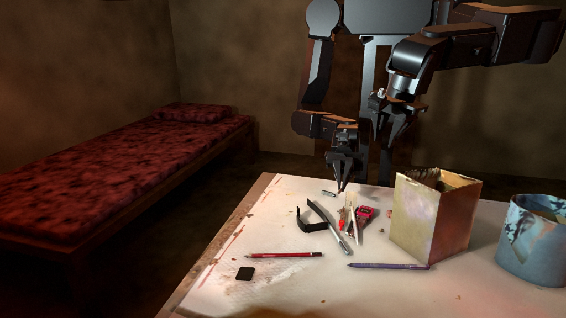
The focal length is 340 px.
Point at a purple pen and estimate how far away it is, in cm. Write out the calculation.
Pixel: (377, 265)
Endpoints: (346, 265), (409, 266)
Span in the image = sqrt((409 - 346)**2 + (266 - 265)**2) = 63 px
Physical span ~ 12.3 cm
Depth = focal length * physical span / span in the image = 340 * 12.3 / 63 = 66.4 cm
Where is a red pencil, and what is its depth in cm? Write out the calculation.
Pixel: (282, 255)
Endpoints: (242, 256), (321, 254)
Span in the image = sqrt((321 - 242)**2 + (256 - 254)**2) = 79 px
Physical span ~ 16.7 cm
Depth = focal length * physical span / span in the image = 340 * 16.7 / 79 = 71.9 cm
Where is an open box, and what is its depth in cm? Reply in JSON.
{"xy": [452, 204], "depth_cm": 64.5}
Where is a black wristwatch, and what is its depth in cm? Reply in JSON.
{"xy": [320, 227], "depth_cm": 79.9}
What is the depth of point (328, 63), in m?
1.166
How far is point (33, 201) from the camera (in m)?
1.543
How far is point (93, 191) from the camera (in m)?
1.625
